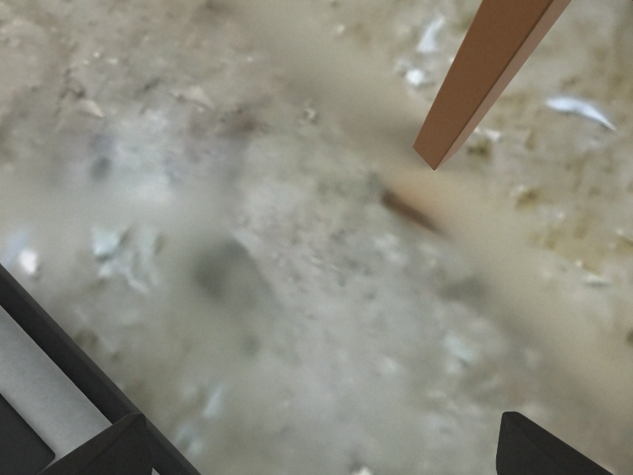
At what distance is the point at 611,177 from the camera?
79.5cm

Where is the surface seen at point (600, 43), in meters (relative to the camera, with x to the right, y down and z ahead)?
(0.430, -0.294, 0.827)

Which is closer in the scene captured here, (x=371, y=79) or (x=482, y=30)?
(x=482, y=30)

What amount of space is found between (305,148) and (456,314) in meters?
0.325

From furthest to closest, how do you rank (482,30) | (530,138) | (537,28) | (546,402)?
1. (530,138)
2. (546,402)
3. (482,30)
4. (537,28)

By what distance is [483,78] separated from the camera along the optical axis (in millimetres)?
526

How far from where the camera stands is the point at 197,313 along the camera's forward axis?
0.774 m

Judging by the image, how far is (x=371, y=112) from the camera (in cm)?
82.0

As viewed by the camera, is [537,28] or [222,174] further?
[222,174]

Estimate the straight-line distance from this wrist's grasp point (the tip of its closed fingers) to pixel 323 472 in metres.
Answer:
0.686

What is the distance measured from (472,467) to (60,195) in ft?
2.297

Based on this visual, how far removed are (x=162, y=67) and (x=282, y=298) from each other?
401mm

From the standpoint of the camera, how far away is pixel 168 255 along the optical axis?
0.789 metres

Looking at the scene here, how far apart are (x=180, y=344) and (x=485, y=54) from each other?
541 mm

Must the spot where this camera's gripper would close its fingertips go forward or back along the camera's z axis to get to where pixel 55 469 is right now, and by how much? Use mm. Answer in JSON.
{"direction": "back", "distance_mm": 28}

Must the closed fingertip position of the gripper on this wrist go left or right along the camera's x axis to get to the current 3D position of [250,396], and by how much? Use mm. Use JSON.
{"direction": "left", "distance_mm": 92}

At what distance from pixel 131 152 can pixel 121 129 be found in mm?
40

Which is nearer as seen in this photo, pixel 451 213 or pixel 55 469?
pixel 55 469

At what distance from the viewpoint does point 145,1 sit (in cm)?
85.8

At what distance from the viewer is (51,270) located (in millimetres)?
787

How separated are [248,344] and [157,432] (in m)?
0.165

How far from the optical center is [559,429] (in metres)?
0.741

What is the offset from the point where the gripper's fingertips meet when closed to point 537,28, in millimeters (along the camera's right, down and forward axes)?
(174, -206, 323)

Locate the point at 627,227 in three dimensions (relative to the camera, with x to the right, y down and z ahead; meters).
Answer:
(0.447, -0.015, 0.784)

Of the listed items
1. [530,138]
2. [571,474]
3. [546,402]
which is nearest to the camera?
[571,474]

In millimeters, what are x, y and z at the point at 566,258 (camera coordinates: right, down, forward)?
(357, 30, 778)

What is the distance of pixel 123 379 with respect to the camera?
29.92 inches
